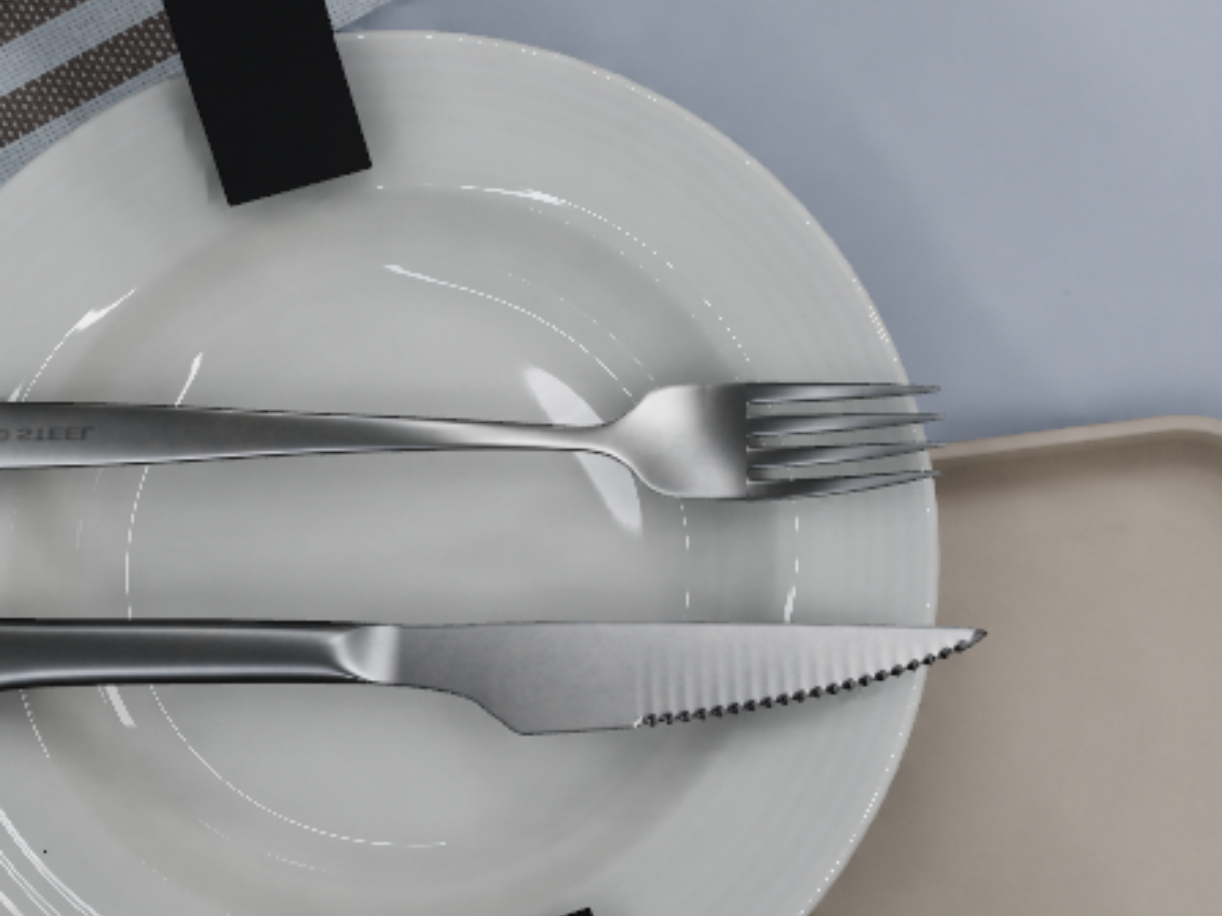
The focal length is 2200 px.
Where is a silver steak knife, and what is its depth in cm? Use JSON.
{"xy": [589, 682], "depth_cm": 41.4}
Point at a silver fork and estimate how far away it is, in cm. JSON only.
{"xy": [709, 460], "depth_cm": 43.8}
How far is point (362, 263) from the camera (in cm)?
45.7
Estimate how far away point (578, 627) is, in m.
0.417
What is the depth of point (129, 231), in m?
0.436
